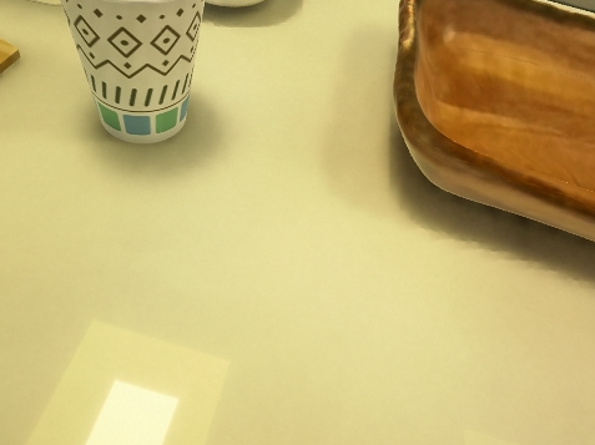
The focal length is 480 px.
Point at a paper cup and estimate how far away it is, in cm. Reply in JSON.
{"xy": [126, 20], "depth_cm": 24.2}
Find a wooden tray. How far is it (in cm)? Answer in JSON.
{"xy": [585, 151], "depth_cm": 38.0}
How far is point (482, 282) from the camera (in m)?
0.29
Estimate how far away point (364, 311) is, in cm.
27.0
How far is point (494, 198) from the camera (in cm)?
30.5
